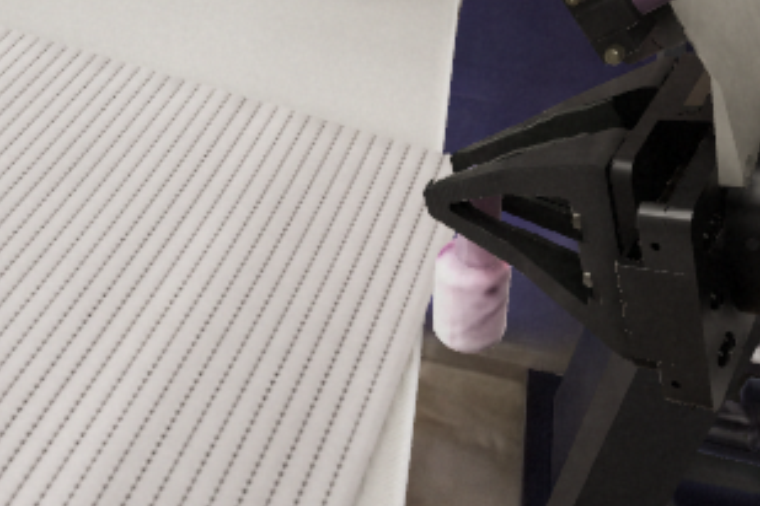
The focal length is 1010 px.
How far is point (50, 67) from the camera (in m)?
0.570
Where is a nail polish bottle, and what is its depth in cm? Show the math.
Pixel: (456, 295)
Edges: (433, 293), (509, 300)
Apparent span = √((509 − 433)² + (300 − 293)²) = 76 px
True span ≈ 2.7 cm
Depth = focal length × true span / apparent span = 1010 × 2.7 / 76 = 35.9 cm
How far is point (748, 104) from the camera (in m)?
0.263
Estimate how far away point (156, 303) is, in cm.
44.3
